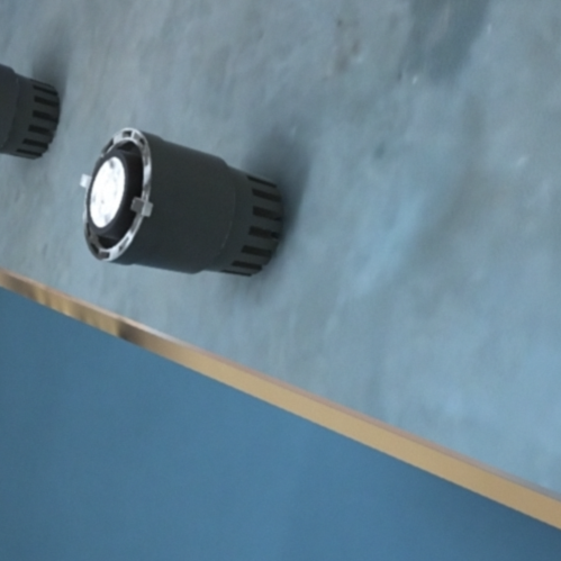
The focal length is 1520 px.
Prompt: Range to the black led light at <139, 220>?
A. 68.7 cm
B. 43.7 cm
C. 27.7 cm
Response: A

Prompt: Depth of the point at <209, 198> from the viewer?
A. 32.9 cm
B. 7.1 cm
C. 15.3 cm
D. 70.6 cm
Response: D

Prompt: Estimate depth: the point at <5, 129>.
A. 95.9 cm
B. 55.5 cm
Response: A

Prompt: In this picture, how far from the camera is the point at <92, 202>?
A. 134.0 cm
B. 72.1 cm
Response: B

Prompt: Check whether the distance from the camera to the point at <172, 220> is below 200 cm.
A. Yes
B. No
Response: A

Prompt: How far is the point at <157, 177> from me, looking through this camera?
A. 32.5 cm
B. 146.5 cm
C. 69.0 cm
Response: C

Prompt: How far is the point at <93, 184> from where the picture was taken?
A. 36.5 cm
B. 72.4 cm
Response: B

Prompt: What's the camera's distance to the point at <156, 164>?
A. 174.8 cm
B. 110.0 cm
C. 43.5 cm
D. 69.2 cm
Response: D

